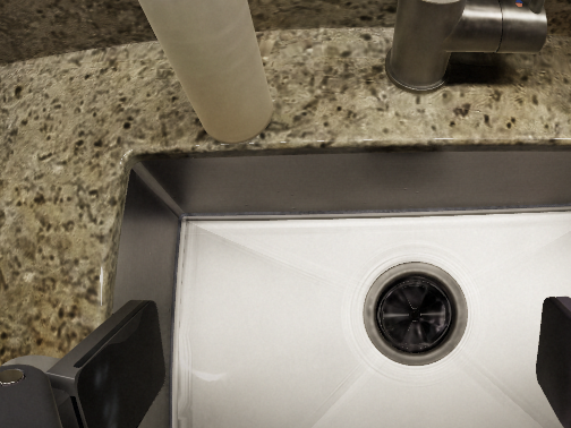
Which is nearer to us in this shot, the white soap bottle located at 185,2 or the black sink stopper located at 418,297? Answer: the white soap bottle
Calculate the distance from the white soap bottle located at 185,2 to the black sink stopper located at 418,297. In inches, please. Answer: roughly 15.2 inches
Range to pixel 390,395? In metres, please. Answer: roughly 0.431 metres
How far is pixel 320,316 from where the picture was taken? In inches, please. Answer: roughly 18.4 inches
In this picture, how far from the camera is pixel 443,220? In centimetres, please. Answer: roughly 47.8 centimetres
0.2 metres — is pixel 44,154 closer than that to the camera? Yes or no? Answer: no
